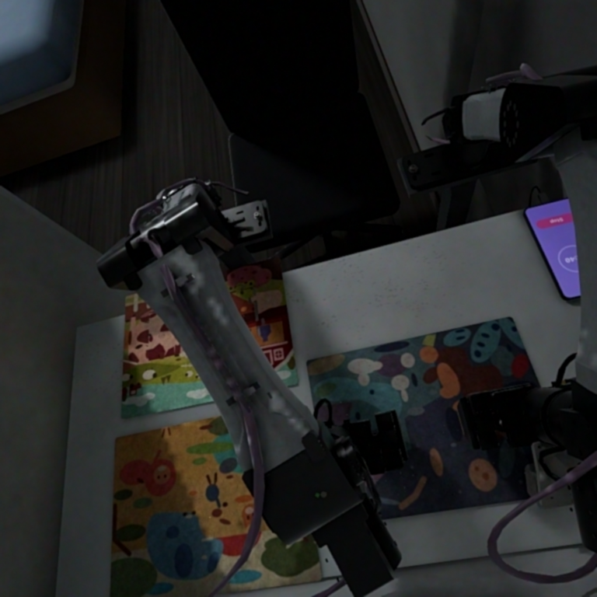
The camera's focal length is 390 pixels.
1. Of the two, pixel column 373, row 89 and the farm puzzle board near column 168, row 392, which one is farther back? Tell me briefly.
Pixel column 373, row 89, by depth.
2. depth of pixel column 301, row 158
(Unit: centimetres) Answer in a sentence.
The depth is 114.2cm.
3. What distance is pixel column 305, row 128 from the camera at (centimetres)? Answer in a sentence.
It's roughly 118.3cm from the lens.
